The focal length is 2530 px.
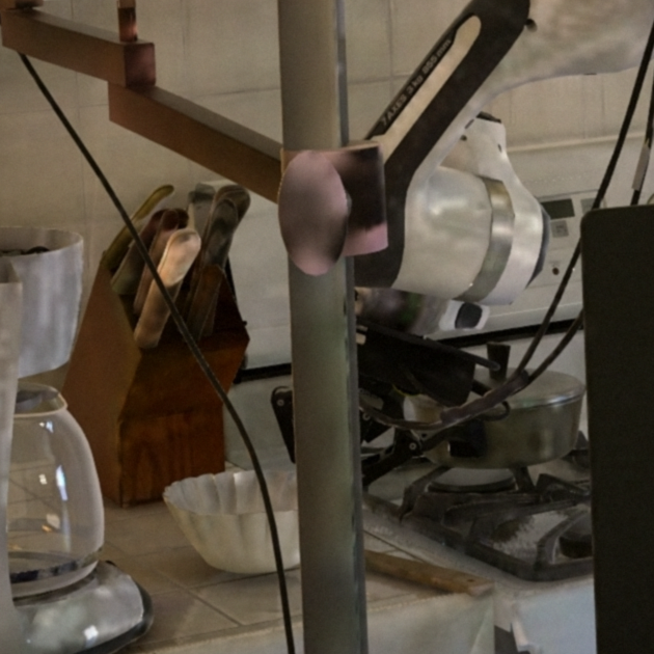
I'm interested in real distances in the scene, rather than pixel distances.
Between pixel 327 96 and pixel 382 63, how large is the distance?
1.39 metres

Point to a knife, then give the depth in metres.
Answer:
[172, 277], 2.079 metres

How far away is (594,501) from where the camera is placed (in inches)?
42.94

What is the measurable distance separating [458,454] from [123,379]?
301 mm

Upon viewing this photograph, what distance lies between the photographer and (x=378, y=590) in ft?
6.48

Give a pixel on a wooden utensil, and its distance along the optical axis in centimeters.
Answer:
(374, 559), 202.5 centimeters

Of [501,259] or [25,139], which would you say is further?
[25,139]

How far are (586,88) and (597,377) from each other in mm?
1589

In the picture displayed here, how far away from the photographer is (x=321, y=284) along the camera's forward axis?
45.72 inches

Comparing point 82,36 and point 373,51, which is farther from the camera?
point 373,51

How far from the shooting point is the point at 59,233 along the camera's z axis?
73.33 inches

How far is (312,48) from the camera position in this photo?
1.15m

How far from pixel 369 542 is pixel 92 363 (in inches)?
12.95

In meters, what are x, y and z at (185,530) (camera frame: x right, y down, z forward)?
(-0.113, 0.162, 2.013)

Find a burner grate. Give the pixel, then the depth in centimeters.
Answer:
(506, 507), 220.8 centimeters

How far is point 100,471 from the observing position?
7.497ft

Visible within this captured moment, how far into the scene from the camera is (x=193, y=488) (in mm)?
2086

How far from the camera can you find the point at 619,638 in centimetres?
110.4

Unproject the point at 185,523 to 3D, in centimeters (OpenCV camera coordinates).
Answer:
(-11.2, 15.5, 199.9)

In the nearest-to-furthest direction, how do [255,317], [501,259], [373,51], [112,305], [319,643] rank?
[319,643], [501,259], [112,305], [255,317], [373,51]
